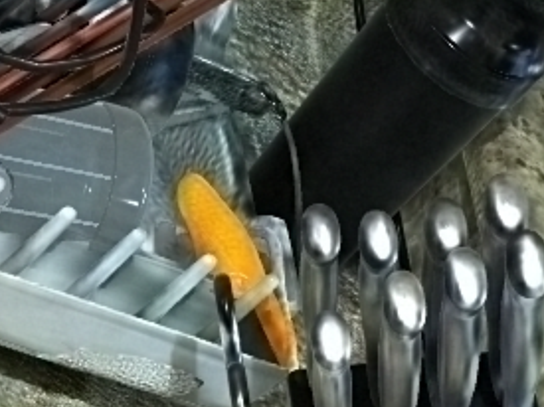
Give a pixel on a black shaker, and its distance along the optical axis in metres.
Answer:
(368,151), 2.028 metres

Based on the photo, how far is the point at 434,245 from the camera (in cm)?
168.0

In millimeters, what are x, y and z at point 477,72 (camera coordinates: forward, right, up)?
(1984, 104, 67)

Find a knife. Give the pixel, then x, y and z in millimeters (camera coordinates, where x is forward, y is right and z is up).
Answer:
(517, 291), at (1645, 103, -37)

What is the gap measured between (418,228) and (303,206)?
143 millimetres

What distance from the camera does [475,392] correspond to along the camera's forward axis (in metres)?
1.764

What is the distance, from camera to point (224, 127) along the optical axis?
2.035 m

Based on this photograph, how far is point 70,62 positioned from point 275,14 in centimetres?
72.4

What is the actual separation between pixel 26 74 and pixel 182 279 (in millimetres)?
162

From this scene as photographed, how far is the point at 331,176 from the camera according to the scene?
2044 millimetres

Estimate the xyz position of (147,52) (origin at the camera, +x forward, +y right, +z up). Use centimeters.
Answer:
(192.1, -6.1, 7.5)

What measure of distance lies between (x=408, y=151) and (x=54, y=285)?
24.1cm

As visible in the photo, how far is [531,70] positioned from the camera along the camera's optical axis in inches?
78.85

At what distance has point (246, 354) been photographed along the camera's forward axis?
1.873 metres

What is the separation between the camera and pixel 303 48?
2.264m

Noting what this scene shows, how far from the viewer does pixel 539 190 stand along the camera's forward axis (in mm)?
2088
